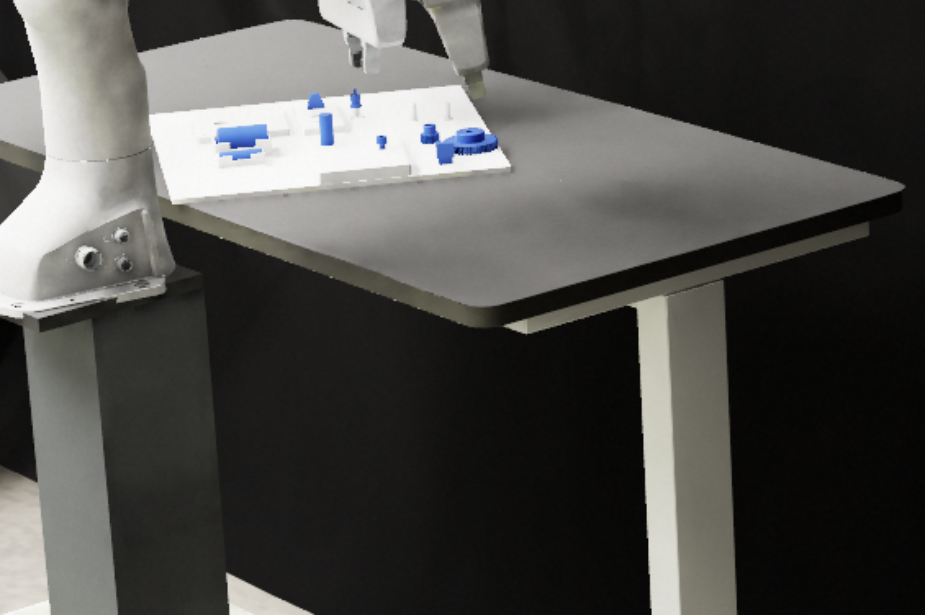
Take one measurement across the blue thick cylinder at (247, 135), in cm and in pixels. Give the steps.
True span ≈ 6.2 cm
Edges: (214, 139), (268, 134)
Span in pixels = sqrt((268 - 214)^2 + (139 - 134)^2) = 54 px
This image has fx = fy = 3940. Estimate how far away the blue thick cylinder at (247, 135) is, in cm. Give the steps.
Distance from the camera = focal length * true span / span in pixels = 3940 * 6.2 / 54 = 452.4 cm
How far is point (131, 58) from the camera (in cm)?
402.9
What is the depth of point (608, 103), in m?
4.700
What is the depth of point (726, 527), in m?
4.228
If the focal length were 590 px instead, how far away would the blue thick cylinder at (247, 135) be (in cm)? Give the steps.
Distance from the camera = focal length * true span / span in pixels = 590 * 6.2 / 54 = 67.7 cm
